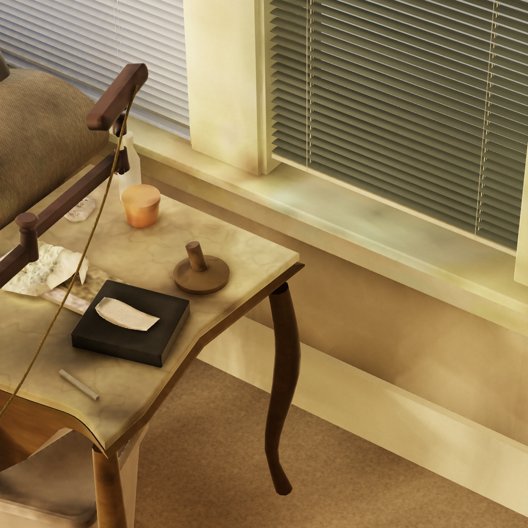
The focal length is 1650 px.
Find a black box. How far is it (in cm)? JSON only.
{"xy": [154, 343], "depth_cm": 274.7}
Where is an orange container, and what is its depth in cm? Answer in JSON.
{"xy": [146, 201], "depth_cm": 301.7}
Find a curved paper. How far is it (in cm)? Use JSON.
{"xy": [129, 317], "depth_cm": 279.6}
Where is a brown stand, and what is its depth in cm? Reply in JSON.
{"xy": [205, 270], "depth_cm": 290.6}
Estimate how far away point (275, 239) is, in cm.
330.2
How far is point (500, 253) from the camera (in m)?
2.998
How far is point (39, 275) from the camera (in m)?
2.891
